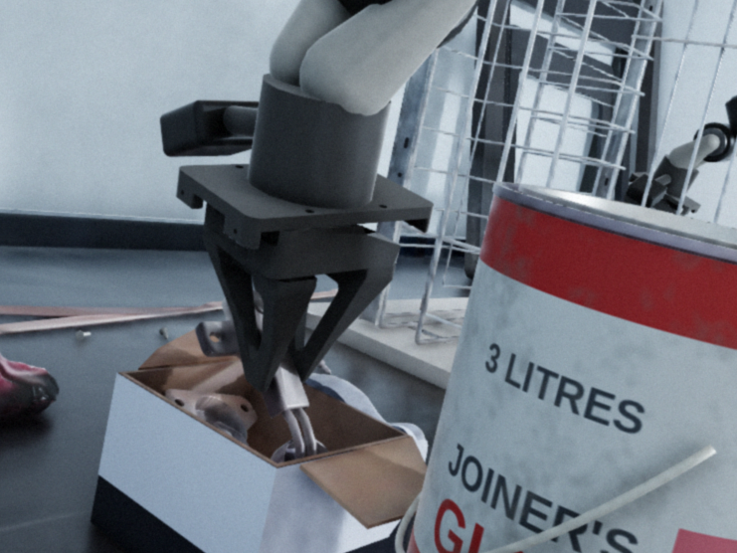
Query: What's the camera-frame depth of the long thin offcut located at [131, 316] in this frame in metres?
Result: Roughly 0.826 meters
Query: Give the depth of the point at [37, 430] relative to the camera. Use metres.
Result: Roughly 0.555 meters
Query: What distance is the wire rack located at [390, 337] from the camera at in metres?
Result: Roughly 0.908 meters
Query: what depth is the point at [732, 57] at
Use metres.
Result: Roughly 1.901 meters
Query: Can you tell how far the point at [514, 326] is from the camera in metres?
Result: Roughly 0.290 meters
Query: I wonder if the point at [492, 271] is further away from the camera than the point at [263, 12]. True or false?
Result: False
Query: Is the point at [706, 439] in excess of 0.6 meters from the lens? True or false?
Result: False
